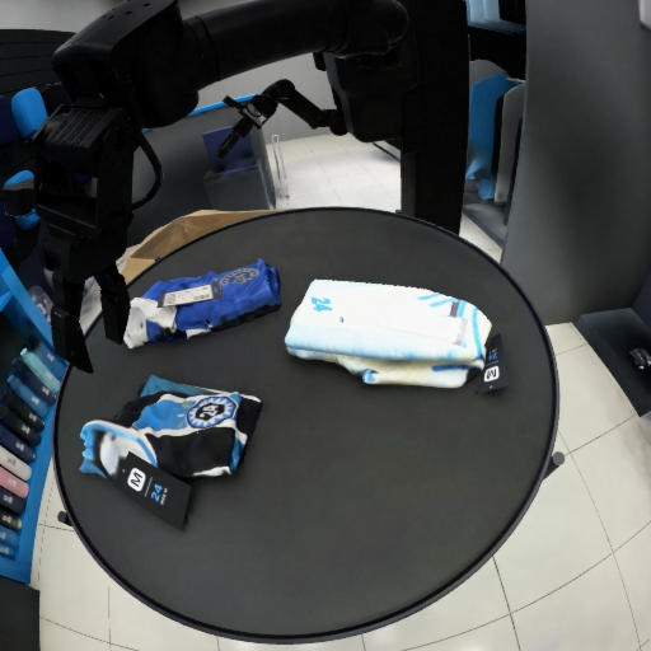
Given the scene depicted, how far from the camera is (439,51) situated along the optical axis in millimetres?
604

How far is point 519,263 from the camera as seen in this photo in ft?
3.529

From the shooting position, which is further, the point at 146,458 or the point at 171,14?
the point at 146,458

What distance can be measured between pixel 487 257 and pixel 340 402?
0.387m

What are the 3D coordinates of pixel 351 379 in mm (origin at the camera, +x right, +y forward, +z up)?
(31, 383, -65)

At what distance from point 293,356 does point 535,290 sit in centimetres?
122.1

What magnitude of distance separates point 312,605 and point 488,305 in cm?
44.7

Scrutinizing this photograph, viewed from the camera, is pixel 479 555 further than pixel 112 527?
No

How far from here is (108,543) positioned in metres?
0.244

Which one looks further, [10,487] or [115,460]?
[10,487]

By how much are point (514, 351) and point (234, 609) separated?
439mm

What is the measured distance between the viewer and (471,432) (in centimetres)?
31.0

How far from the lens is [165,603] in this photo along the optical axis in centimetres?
20.3

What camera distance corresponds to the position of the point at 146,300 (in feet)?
1.514

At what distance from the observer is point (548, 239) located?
0.991 m

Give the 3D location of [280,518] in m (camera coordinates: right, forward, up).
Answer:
(-0.044, 0.271, -0.187)

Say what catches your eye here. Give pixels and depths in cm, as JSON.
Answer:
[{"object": "folded blue jersey", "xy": [148, 323], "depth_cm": 45.4}, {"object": "bottle", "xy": [28, 453], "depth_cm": 97.7}]

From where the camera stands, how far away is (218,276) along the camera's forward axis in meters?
0.531
